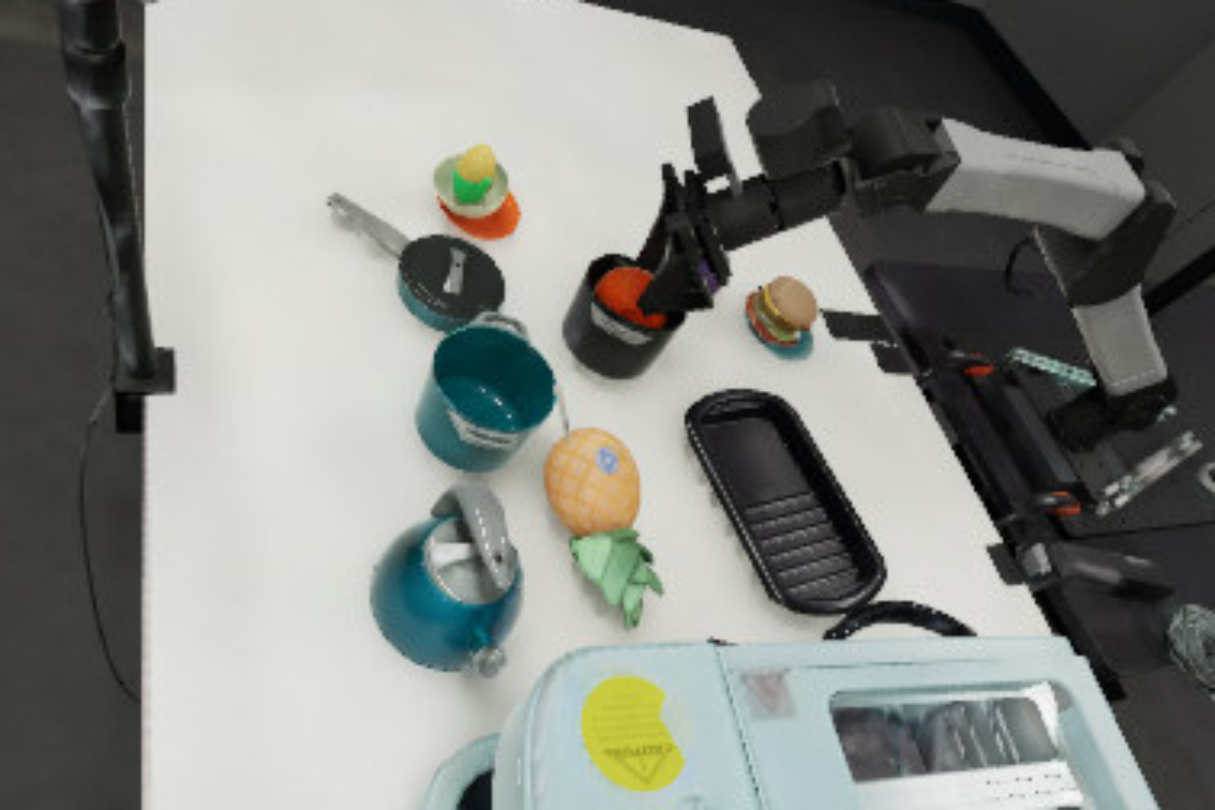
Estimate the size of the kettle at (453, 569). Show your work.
Real span ~ 15.1 cm
Opposite edges: (424, 665), (481, 482)
Span in pixels = sqrt((481 - 424)**2 + (665 - 482)**2) = 192 px
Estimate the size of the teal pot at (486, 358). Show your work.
Real span ~ 14.0 cm
Opposite edges: (435, 455), (529, 334)
Span in pixels = sqrt((529 - 435)**2 + (455 - 334)**2) = 153 px
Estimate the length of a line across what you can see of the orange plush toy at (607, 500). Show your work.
Real span ~ 7.2 cm
Opposite edges: (562, 521), (639, 487)
Span in pixels = sqrt((639 - 562)**2 + (521 - 487)**2) = 84 px
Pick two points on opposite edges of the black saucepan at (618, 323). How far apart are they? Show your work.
Real span ~ 10.9 cm
Opposite edges: (578, 283), (655, 359)
Span in pixels = sqrt((655 - 578)**2 + (359 - 283)**2) = 108 px
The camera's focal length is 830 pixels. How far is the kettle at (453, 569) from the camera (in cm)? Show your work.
Depth = focal length * real span / span in pixels = 830 * 15.1 / 192 = 65.3 cm
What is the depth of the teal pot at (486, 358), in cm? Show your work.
Depth = focal length * real span / span in pixels = 830 * 14.0 / 153 = 75.9 cm
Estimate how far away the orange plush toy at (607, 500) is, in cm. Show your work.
Depth = focal length * real span / span in pixels = 830 * 7.2 / 84 = 71.1 cm
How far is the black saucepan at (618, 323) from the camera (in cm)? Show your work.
Depth = focal length * real span / span in pixels = 830 * 10.9 / 108 = 83.8 cm
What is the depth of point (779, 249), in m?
1.123
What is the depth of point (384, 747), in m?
0.604
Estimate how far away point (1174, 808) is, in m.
1.866
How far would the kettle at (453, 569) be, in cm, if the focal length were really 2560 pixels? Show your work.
Depth = focal length * real span / span in pixels = 2560 * 15.1 / 192 = 201.3 cm
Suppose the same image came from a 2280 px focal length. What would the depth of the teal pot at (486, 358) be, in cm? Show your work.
Depth = focal length * real span / span in pixels = 2280 * 14.0 / 153 = 208.6 cm
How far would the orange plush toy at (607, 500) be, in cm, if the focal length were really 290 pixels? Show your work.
Depth = focal length * real span / span in pixels = 290 * 7.2 / 84 = 24.9 cm
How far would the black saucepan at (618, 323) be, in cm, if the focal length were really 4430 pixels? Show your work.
Depth = focal length * real span / span in pixels = 4430 * 10.9 / 108 = 447.1 cm
